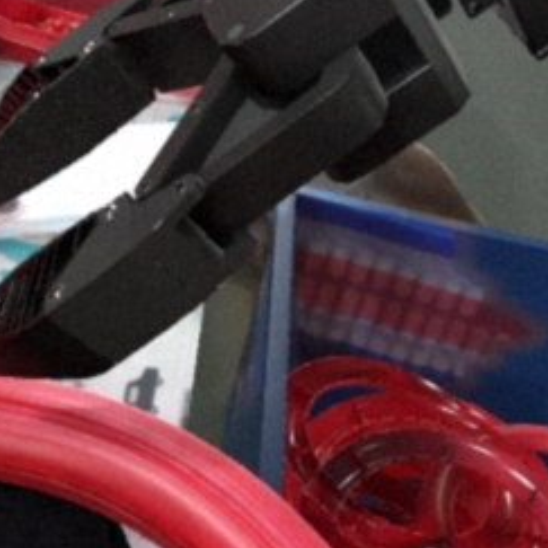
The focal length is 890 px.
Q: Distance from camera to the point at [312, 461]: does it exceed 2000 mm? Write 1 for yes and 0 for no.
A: 0
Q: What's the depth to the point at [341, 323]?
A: About 1236 mm
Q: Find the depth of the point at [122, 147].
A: About 488 mm
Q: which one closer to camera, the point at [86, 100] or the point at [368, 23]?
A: The point at [368, 23]
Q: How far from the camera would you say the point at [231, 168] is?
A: About 220 mm
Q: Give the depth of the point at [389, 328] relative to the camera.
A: About 1238 mm
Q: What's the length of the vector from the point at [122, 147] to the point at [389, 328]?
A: About 801 mm
